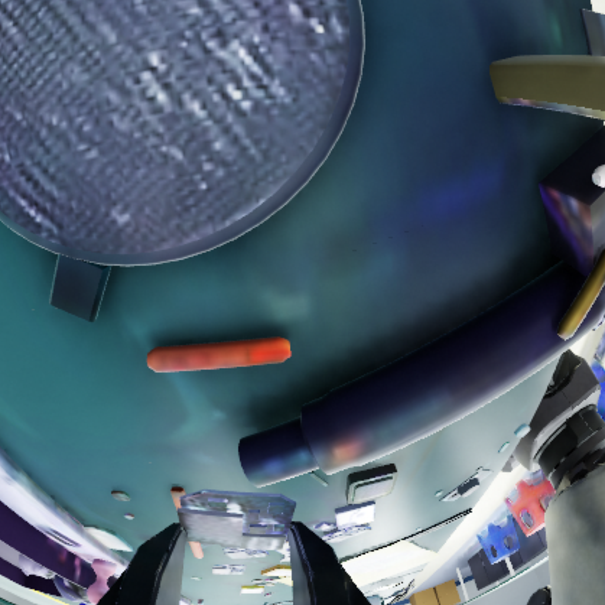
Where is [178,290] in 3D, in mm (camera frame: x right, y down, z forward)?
(-38, -3, 101)

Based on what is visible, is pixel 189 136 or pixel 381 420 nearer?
pixel 189 136

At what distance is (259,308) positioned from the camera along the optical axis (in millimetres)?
110

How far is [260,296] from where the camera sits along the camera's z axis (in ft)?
0.353

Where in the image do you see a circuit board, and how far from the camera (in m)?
(251, 527), 0.083 m

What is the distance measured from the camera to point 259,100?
69 millimetres

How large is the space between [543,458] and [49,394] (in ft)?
1.395

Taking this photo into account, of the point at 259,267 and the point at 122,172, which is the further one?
the point at 259,267

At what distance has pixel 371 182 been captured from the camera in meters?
0.095

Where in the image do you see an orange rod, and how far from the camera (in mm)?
(179, 355), 105 mm

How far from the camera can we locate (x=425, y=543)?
306mm

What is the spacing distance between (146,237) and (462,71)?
0.342 feet

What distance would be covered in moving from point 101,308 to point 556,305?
0.159m

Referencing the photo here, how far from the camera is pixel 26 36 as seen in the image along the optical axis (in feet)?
0.150

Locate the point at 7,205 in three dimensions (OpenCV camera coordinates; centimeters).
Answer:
(-8.0, -2.6, 6.7)

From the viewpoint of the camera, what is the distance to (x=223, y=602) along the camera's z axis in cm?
37.5

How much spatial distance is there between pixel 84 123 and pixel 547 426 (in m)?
0.400

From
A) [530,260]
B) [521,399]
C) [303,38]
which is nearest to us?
[303,38]

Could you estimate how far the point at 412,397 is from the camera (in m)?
0.108

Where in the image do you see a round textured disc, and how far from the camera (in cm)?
(194, 46), 5.9 cm
